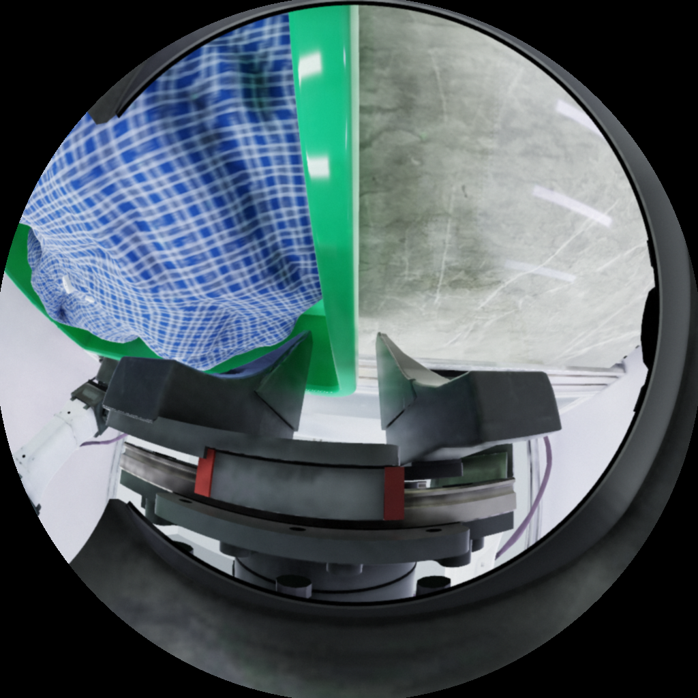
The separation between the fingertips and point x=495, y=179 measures 11.9 centimeters.
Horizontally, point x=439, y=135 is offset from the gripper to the right.
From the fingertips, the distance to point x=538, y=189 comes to 13.8 centimeters.
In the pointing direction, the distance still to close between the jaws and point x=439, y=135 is 3.2 centimeters.
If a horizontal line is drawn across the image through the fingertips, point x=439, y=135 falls above it.
